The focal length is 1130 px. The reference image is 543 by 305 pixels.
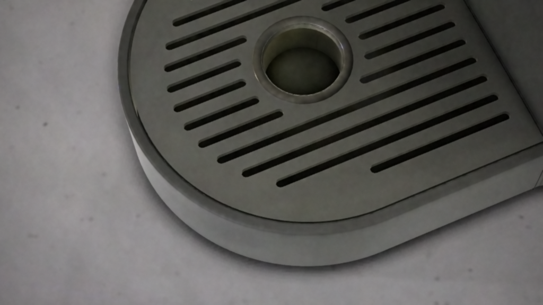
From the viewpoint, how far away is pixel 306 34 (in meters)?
0.326

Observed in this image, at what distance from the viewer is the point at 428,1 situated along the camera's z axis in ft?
1.062

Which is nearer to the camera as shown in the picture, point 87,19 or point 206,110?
point 206,110

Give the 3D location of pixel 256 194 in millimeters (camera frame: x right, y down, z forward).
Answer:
(-4, 11, 300)

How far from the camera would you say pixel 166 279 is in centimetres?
32.2

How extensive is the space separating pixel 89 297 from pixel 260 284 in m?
0.049

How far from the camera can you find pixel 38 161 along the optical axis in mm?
339

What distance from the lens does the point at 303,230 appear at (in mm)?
295

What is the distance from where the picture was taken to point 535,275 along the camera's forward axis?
0.320 m

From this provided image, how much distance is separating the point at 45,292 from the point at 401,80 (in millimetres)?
117

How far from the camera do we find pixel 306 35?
1.071 feet

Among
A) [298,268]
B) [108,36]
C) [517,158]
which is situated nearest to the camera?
[517,158]

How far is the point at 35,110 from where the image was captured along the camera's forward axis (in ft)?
1.137

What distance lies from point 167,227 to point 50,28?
7.9 cm

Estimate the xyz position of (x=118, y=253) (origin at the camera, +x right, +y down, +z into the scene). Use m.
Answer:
(-0.044, 0.029, 0.326)

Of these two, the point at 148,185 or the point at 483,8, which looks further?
the point at 148,185

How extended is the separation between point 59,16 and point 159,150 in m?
0.079

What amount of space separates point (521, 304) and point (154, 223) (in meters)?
0.108

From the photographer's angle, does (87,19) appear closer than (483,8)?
No

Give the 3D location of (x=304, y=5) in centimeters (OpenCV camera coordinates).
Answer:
(0.9, -4.2, 32.4)

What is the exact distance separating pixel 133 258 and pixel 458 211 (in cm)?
9.4

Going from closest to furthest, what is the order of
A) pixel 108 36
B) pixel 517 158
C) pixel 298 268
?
1. pixel 517 158
2. pixel 298 268
3. pixel 108 36

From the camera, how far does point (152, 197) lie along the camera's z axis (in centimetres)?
33.3
